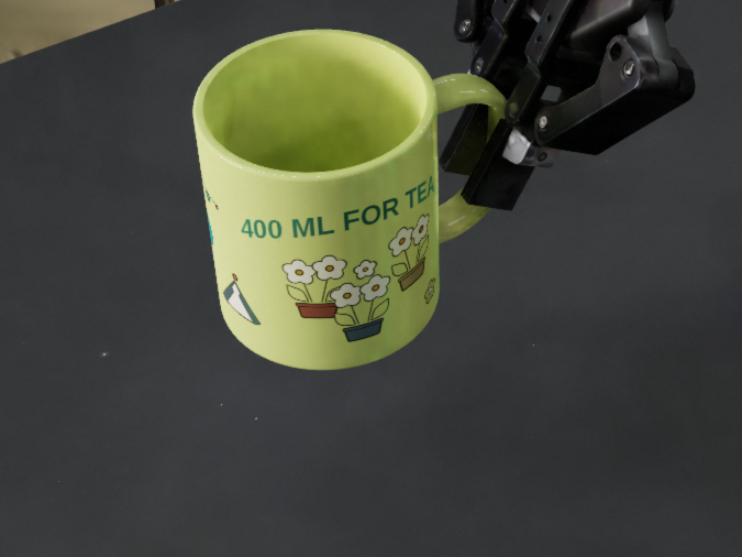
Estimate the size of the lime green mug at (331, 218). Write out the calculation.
Physical size: about 12.5 cm
Edges: (308, 369), (361, 33)
Size in pixels = sqrt((361 - 308)^2 + (369 - 33)^2) = 340 px
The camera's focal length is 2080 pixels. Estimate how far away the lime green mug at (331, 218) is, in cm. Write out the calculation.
Depth = focal length * physical size / size in pixels = 2080 * 12.5 / 340 = 76.5 cm
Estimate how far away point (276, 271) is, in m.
0.73
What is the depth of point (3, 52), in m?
2.22
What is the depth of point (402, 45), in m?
1.04
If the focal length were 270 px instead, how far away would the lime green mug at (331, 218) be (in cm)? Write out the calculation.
Depth = focal length * physical size / size in pixels = 270 * 12.5 / 340 = 9.9 cm
